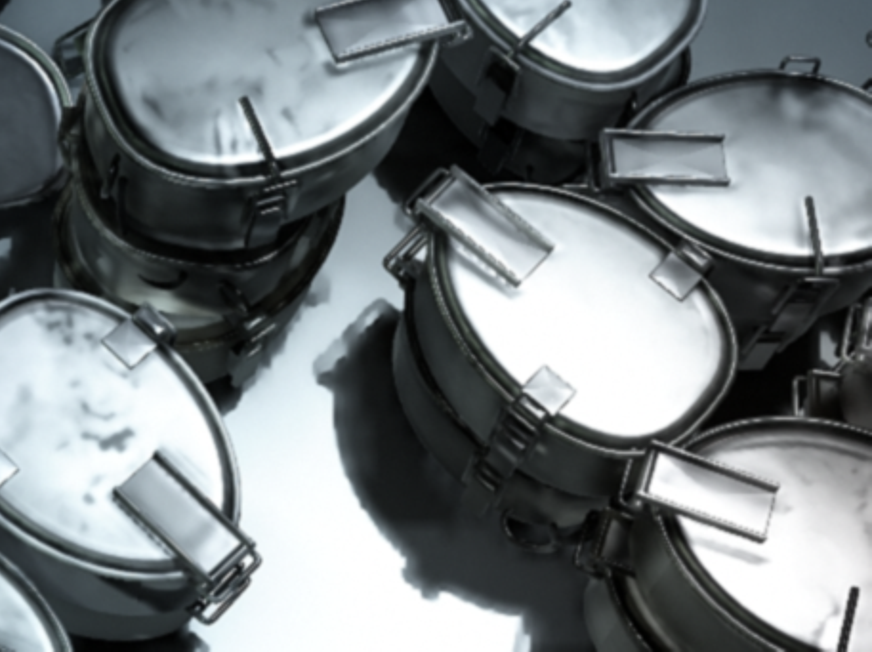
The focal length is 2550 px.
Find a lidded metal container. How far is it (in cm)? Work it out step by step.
Location: (342, 63)
Opposite edges: (85, 78), (407, 113)
Span in pixels = √((407 - 85)² + (113 - 78)²) = 324 px
Physical span ≈ 14.9 cm
Distance from the camera = focal length · physical span / span in pixels = 2550 · 14.9 / 324 = 117.3 cm
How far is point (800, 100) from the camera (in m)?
1.304
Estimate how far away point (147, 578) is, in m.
1.133
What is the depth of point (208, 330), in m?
1.266
